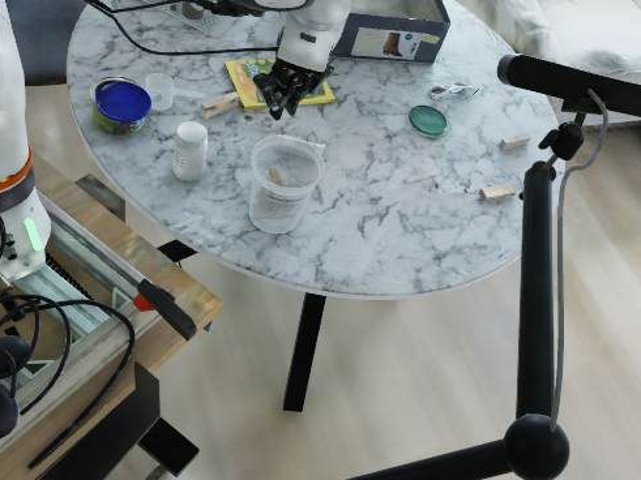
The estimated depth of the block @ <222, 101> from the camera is 124 centimeters.
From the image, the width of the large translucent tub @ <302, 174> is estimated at 10 centimeters.
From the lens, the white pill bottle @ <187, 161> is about 110 centimeters away.
